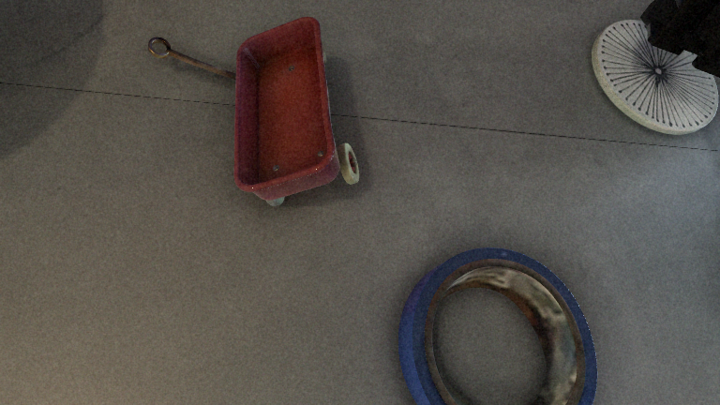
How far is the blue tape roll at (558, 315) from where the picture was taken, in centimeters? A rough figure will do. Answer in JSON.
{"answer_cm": 21}
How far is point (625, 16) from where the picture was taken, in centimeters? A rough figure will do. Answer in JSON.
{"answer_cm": 34}
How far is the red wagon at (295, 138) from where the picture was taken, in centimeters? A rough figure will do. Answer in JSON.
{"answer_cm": 21}
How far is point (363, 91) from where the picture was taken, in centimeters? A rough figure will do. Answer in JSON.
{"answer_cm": 26}
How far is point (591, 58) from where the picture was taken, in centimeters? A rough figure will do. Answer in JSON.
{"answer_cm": 31}
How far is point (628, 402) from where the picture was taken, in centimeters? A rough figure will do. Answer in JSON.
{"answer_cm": 22}
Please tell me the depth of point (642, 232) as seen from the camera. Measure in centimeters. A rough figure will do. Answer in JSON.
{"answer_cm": 26}
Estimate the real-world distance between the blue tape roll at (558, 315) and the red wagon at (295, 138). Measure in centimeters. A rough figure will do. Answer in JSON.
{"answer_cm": 16}
